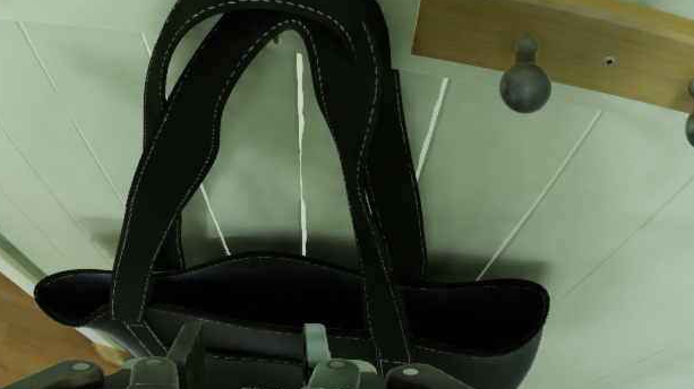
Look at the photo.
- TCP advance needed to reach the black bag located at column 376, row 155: 11.3cm.
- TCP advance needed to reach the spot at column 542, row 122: 10.9cm.
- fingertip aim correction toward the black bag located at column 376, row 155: 5.6cm right and 6.1cm up.
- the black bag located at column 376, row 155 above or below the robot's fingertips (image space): Above.
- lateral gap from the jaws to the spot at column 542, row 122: 14.6cm right.
